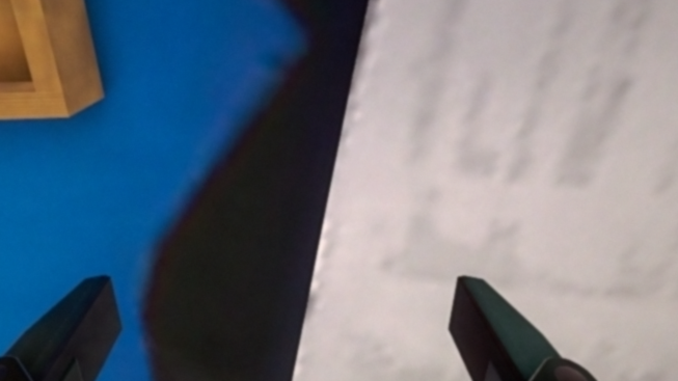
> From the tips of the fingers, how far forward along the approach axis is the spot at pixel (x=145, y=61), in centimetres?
3.4 centimetres from the fingertips.
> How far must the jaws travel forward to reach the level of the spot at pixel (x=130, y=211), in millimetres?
I'd say 34 millimetres.
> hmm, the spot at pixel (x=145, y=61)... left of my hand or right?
Left, judging by the image.
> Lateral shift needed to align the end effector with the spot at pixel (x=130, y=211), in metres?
I'd say 0.064 metres to the left.
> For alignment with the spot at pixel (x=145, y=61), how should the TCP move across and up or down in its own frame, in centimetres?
Move 4.9 centimetres to the left and 6.0 centimetres up.
